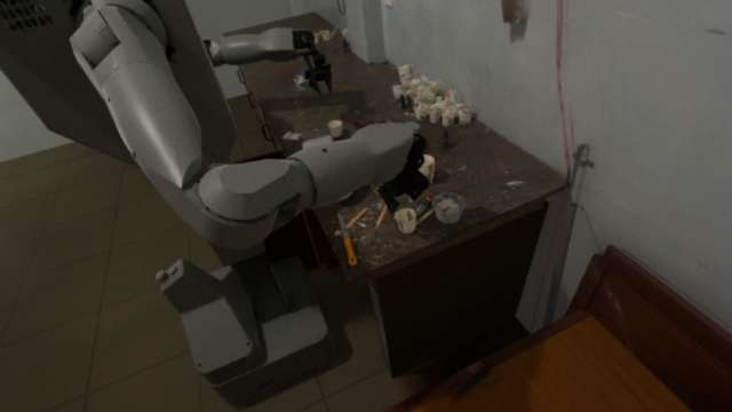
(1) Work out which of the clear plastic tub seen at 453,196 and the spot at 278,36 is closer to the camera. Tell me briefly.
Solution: The clear plastic tub seen at 453,196, I think.
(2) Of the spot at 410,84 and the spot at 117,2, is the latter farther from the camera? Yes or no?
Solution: No.
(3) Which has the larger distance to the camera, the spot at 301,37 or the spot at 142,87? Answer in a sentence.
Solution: The spot at 301,37 sits farther back.
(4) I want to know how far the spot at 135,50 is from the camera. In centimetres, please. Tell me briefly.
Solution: Around 59.7 centimeters.
